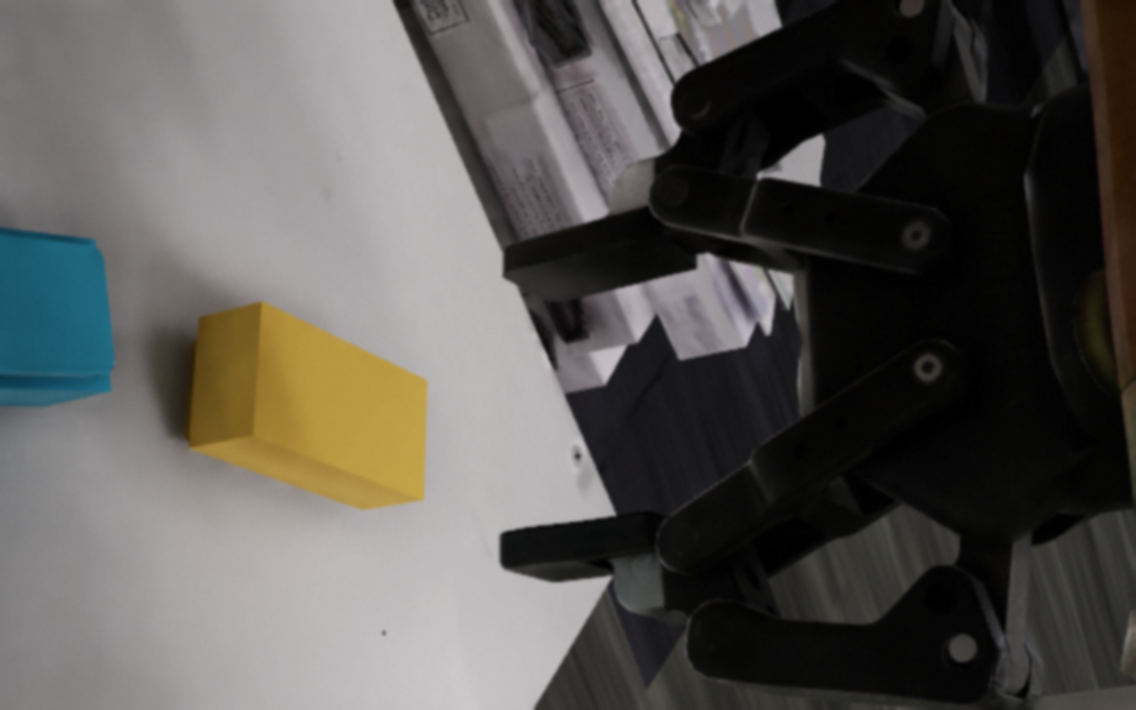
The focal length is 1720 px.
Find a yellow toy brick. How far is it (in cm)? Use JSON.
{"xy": [270, 416], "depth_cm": 38.5}
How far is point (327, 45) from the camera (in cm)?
47.1
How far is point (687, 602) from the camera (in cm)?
32.5
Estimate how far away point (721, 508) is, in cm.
32.1
